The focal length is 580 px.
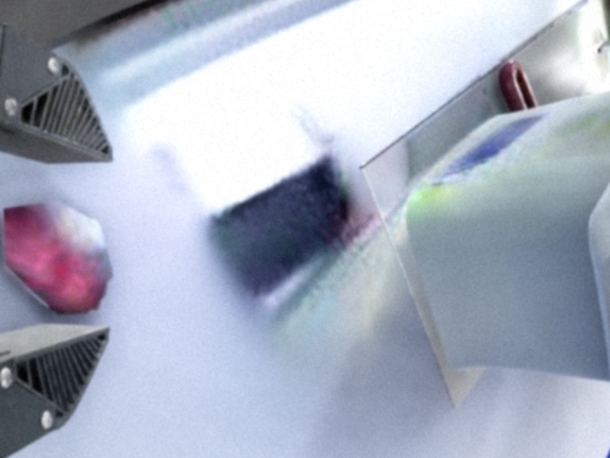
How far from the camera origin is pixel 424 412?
0.340 meters

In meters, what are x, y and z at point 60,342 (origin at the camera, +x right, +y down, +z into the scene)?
(-0.069, 0.031, 0.151)

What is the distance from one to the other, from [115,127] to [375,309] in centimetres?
16.8

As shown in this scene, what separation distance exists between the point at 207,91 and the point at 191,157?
30 mm

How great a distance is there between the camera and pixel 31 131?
0.443 ft

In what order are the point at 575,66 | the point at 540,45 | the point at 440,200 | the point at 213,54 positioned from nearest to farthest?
the point at 213,54 < the point at 440,200 < the point at 540,45 < the point at 575,66

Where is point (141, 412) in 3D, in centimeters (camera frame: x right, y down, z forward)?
(-6.6, 7.3, 21.9)

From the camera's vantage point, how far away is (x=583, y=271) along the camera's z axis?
0.849 feet

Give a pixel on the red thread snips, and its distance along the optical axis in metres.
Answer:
(515, 96), 0.390 metres

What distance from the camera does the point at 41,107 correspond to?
14.2 cm

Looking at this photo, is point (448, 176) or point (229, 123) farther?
point (448, 176)

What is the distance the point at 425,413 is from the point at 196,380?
167 mm

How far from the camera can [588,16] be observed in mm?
538

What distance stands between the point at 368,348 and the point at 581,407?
1.110 feet

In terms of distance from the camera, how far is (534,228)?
27.0cm

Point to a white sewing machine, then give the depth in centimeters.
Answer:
(524, 212), 27.2 centimeters

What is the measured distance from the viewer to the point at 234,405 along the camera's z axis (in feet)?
0.816

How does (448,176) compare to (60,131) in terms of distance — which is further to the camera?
(448,176)

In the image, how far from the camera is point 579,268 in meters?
0.260
